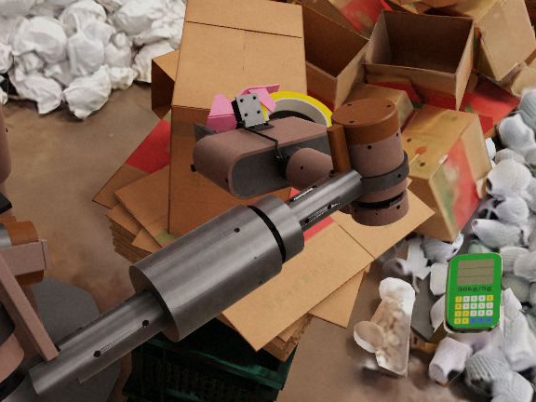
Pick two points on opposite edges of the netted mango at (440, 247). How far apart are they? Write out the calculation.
Physical size: about 13.6 cm
Edges: (420, 251), (461, 245)
Size in the image = sqrt((461 - 420)^2 + (251 - 245)^2) = 41 px
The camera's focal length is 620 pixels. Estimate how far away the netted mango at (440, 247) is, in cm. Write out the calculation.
Depth = focal length * physical size / size in the image = 620 * 13.6 / 41 = 205.7 cm
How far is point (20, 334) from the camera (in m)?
1.394
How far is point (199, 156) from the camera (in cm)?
64.3
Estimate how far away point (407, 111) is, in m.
2.020
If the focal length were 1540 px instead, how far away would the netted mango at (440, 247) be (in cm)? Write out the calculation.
Depth = focal length * physical size / size in the image = 1540 * 13.6 / 41 = 510.8 cm
